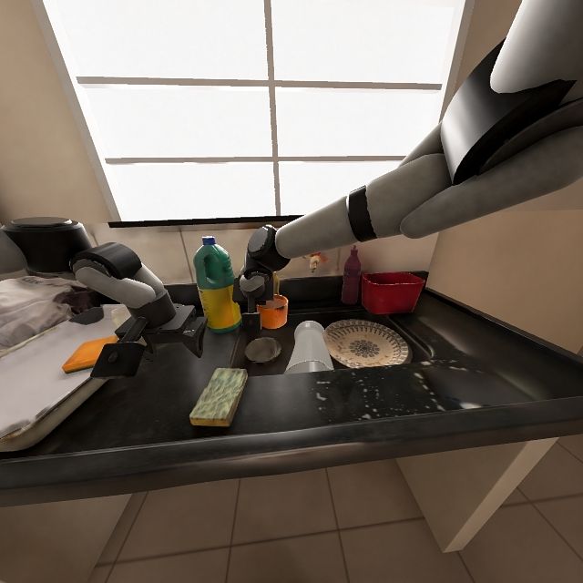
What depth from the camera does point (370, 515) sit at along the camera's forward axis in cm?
76.7

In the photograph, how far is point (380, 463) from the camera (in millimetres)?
927

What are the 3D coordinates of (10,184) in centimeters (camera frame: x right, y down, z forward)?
(-90.8, -34.6, 58.1)

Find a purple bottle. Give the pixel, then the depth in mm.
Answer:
[349,293], 710 mm

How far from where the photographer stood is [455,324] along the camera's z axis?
1.895ft

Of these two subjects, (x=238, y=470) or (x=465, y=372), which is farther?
(x=465, y=372)

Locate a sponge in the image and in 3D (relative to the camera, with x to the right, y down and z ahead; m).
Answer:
(214,395), at (-0.148, 0.200, 0.345)

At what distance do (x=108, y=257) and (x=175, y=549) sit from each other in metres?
1.168

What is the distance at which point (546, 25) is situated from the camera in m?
0.083

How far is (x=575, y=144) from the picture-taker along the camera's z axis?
99 mm

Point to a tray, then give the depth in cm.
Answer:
[7,442], 26.8 cm

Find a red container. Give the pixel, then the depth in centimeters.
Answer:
[394,290], 60.4 centimeters

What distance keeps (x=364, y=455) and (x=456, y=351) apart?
1.258 feet

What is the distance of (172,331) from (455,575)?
1262 mm

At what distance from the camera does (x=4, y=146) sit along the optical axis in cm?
54.6

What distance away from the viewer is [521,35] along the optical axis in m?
0.092

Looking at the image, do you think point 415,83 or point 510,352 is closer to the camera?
point 510,352

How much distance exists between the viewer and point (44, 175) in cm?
57.9

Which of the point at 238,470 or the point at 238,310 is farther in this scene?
the point at 238,310

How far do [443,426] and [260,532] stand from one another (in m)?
0.963

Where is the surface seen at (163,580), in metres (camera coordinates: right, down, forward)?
(-0.456, 1.030, 0.641)
